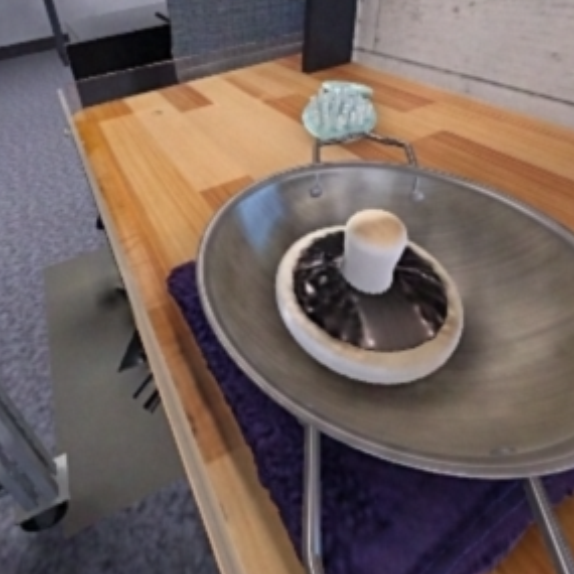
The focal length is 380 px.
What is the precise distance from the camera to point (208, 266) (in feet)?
0.358

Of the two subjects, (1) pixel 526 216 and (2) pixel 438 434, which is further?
(1) pixel 526 216

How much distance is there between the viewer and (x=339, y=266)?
118 mm

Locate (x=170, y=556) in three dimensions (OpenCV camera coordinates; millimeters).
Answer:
(-160, 313, 575)

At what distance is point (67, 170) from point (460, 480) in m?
1.382

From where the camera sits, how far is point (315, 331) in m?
0.112

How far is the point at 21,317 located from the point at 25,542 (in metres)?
0.399

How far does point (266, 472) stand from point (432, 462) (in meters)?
0.044

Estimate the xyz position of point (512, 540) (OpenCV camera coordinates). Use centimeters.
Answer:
(4.2, 4.6, 11.3)

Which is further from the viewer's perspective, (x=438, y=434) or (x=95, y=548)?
(x=95, y=548)

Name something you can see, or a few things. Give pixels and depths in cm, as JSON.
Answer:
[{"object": "light blue brush", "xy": [321, 121], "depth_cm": 23.0}, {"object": "wok", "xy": [566, 353], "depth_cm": 11.4}]

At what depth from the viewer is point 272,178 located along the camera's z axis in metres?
0.137

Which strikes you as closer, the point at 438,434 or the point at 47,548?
the point at 438,434

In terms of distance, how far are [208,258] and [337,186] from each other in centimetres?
6.3

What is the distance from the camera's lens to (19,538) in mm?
558

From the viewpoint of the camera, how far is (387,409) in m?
0.117

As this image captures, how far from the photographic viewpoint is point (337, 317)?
0.112 meters

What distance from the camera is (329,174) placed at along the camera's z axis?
144 mm
